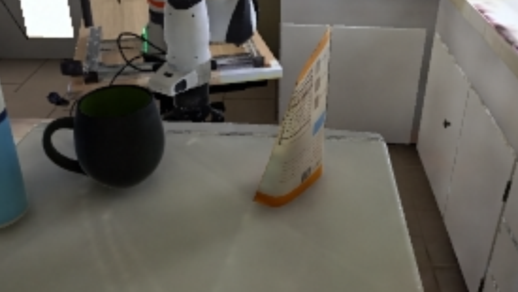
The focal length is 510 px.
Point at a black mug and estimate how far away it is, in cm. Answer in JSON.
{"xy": [110, 127], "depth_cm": 56.8}
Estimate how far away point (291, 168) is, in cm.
58.0
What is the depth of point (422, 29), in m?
2.318
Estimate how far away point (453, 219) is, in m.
1.923
